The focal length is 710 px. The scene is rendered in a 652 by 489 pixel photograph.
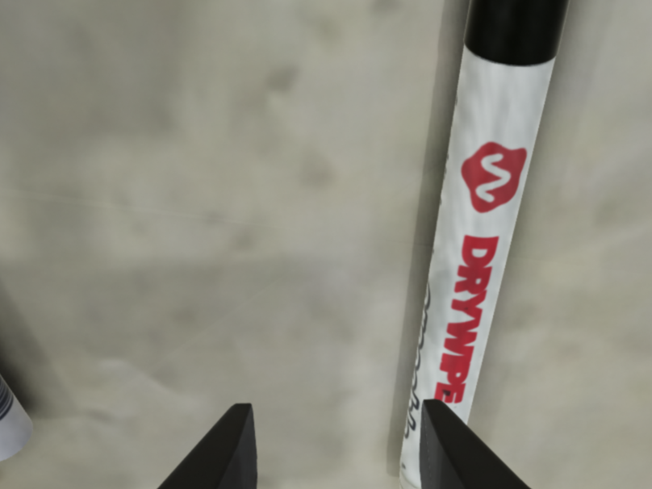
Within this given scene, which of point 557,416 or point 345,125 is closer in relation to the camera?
point 345,125

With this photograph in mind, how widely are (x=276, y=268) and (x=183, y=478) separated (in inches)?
2.78

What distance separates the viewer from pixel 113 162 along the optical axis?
134mm

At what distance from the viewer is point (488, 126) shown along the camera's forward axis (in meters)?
0.114

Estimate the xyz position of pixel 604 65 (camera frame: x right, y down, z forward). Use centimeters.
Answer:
(4.9, -3.1, 12.3)

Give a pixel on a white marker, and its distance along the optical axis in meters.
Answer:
[461,306], 0.138 meters

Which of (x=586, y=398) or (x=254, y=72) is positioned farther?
(x=586, y=398)

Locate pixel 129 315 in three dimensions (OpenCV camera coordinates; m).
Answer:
(-0.044, 0.016, 0.159)

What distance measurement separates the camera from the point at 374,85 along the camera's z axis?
0.410 feet

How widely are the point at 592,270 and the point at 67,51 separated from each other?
0.372ft

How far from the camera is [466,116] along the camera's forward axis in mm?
116

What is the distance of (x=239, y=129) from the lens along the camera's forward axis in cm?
13.0

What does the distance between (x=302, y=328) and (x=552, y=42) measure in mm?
85

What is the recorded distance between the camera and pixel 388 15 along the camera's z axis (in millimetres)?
117

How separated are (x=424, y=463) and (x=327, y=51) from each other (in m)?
0.070

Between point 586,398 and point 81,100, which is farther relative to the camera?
point 586,398

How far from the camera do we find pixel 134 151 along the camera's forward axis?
13.3cm

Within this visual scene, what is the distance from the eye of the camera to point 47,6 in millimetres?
116
